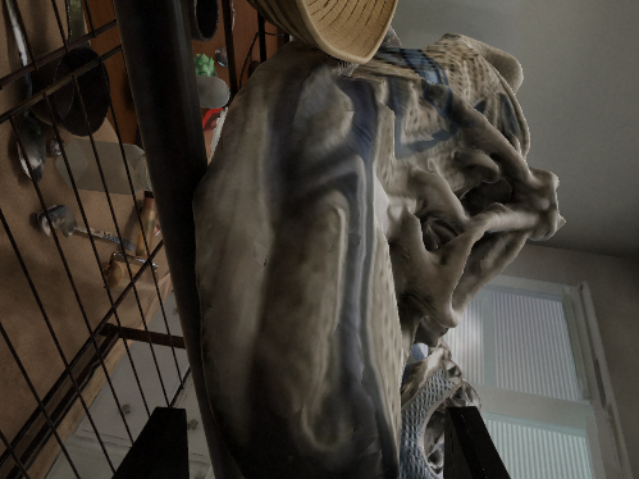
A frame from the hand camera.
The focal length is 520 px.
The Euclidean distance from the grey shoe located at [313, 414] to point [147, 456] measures 0.03 meters.
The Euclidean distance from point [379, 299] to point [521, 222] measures 0.09 meters.
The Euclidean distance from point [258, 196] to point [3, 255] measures 0.45 meters.
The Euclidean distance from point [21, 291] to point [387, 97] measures 0.48 meters.
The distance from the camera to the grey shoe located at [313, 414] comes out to 0.11 meters.
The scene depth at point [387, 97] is 0.18 meters.
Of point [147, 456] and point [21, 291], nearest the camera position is point [147, 456].
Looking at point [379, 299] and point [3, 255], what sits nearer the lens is point [379, 299].
